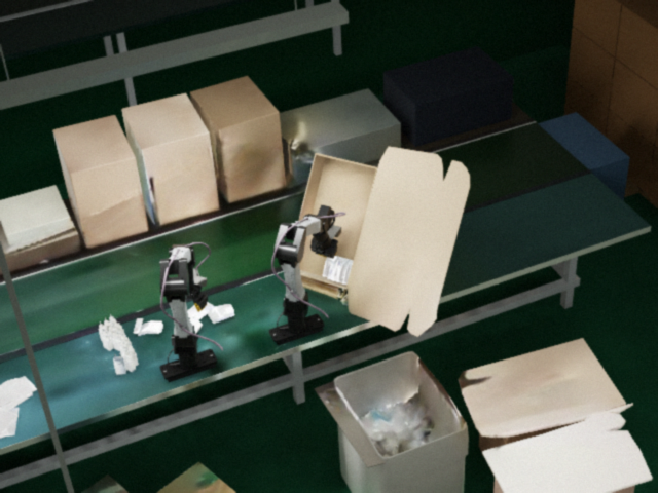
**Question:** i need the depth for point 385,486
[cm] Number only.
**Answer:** 413

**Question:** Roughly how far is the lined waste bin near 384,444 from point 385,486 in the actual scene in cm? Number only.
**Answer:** 24

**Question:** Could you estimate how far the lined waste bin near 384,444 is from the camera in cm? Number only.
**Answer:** 434

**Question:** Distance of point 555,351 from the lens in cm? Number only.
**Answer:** 452

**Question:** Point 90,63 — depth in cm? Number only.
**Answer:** 341

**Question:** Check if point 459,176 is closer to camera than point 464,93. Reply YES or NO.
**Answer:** YES

